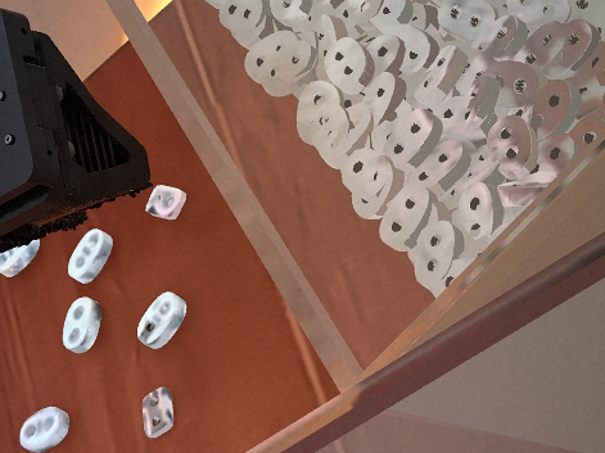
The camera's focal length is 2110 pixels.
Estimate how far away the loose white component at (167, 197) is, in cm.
88.5
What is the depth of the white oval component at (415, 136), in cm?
69.2
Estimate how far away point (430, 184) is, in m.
0.673
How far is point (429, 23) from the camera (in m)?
0.722
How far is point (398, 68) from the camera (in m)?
0.713
